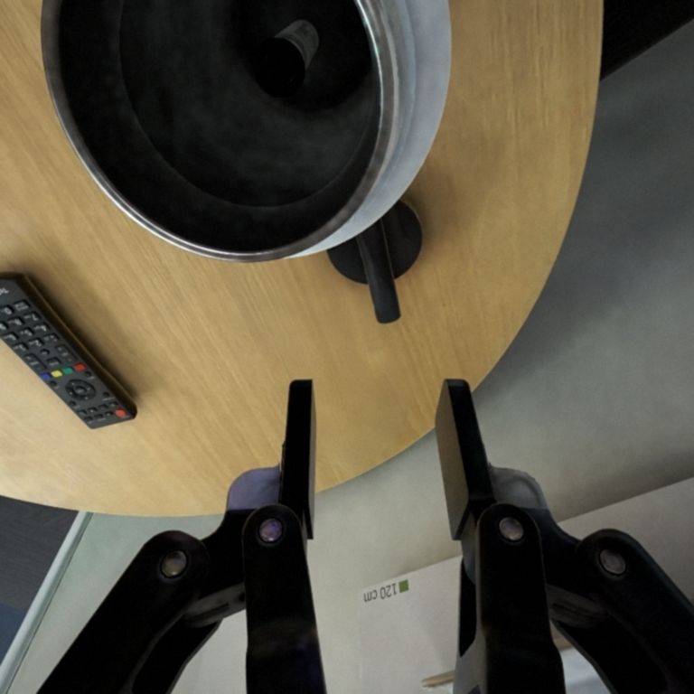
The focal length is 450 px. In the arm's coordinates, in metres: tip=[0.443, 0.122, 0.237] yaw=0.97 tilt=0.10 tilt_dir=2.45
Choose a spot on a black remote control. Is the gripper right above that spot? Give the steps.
Black remote control: at (83, 373)
Where the gripper would land: (360, 199)
Offset right in the picture ≈ -0.231 m
Offset up in the picture ≈ -0.158 m
Picture right, in the arm's axes = (cos(yaw), sin(yaw)) = (cos(0.97), sin(0.97)) = (0.565, 0.825)
Picture up, in the arm's axes = (-sin(yaw), cos(yaw)) = (-0.825, 0.565)
Move = offset right · picture right + offset up · picture up = -0.231 · (0.565, 0.825) + (-0.158) · (-0.825, 0.565) = (0.000, -0.280) m
Target = tip + move = (0.443, 0.122) + (0.000, -0.280) = (0.443, -0.158) m
Length of the move = √(0.000² + (-0.280)²) = 0.280 m
Lined up (within 0.02 m)? 0.280 ≥ 0.02, so no
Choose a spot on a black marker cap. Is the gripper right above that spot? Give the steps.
Black marker cap: at (277, 76)
Where the gripper would land: (360, 199)
Offset right in the picture ≈ -0.032 m
Offset up in the picture ≈ 0.071 m
Picture right, in the arm's axes = (cos(yaw), sin(yaw)) = (cos(0.97), sin(0.97)) = (0.565, 0.825)
Picture up, in the arm's axes = (-sin(yaw), cos(yaw)) = (-0.825, 0.565)
Move = offset right · picture right + offset up · picture up = -0.032 · (0.565, 0.825) + 0.071 · (-0.825, 0.565) = (-0.077, 0.014) m
Target = tip + move = (0.443, 0.122) + (-0.077, 0.014) = (0.366, 0.136) m
Length of the move = √((-0.077)² + 0.014²) = 0.078 m
Lined up (within 0.02 m)? 0.078 ≥ 0.02, so no
